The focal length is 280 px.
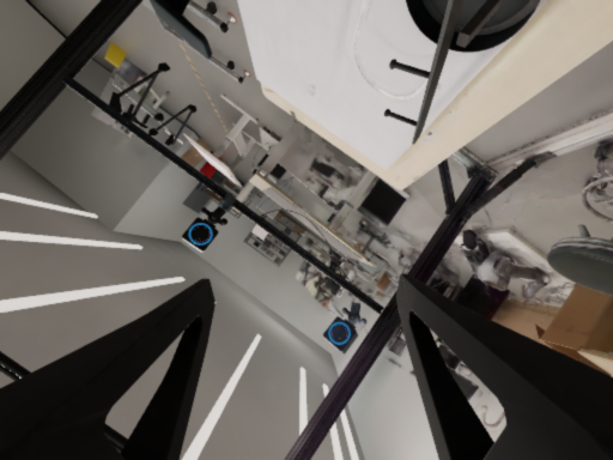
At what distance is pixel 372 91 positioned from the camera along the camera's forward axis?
0.598m

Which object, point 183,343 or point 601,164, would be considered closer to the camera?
point 183,343

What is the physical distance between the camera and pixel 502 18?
1.108 feet

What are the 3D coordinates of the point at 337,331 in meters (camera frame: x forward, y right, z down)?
(1.399, 0.152, 0.504)

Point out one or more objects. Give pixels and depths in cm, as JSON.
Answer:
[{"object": "office chair", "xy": [165, 8], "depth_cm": 78.6}, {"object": "stool", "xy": [587, 253], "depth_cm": 91.3}, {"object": "black peg stand", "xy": [445, 18], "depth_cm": 18.6}]

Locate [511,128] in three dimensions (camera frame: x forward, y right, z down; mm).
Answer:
(1243, 908, -447)

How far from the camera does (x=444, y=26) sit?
0.190 m

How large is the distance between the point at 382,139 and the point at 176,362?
73.7cm

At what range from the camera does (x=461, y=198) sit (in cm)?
156.1

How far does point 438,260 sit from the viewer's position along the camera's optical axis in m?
1.489

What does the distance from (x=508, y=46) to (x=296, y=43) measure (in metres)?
0.414

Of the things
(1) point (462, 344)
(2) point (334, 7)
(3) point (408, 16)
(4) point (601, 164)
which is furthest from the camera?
(4) point (601, 164)

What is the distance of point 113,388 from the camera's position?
0.197 feet

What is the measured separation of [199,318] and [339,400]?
5.067ft

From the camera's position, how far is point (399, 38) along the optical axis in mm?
452

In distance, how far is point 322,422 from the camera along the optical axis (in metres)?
1.390

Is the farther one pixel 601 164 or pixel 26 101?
pixel 26 101

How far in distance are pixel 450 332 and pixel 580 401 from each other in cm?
3.1
